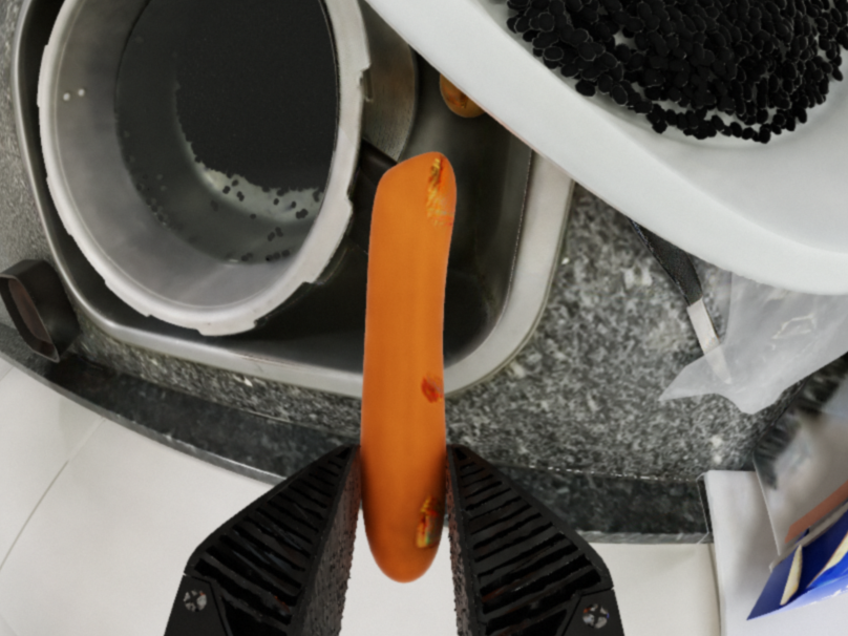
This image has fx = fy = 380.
The orange carrot has a width of two centimetres.
Comparing the orange carrot with the translucent white plastic tub @ (821, 435), the nearer to the camera is the orange carrot.
